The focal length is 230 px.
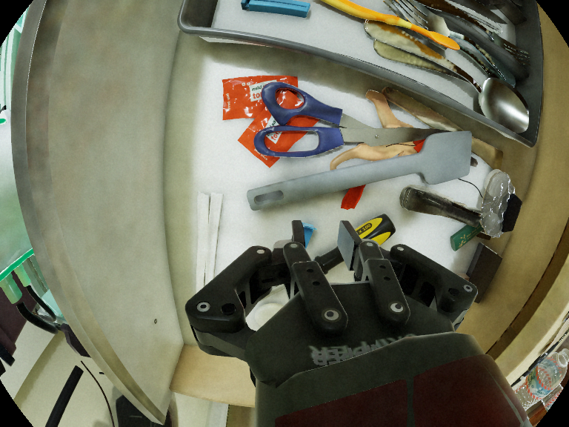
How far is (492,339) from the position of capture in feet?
0.780

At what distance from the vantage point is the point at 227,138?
200mm

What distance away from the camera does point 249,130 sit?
0.639ft

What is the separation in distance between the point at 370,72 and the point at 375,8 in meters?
0.096

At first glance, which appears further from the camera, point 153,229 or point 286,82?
point 153,229

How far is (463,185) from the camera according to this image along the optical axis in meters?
0.221

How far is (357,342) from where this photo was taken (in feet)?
0.214

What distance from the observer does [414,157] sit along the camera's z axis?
7.62 inches

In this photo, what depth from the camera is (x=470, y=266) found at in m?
0.267

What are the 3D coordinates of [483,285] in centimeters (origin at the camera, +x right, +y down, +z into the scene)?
(35.2, 12.8, 27.8)

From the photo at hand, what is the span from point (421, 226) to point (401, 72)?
0.176 meters

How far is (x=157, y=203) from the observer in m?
0.209

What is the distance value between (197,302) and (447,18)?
32.1 cm

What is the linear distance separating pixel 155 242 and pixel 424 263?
0.239 meters

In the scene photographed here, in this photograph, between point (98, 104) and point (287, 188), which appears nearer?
point (98, 104)

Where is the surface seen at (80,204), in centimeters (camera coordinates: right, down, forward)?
(-12.3, -0.5, 9.8)

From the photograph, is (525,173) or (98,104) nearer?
(98,104)
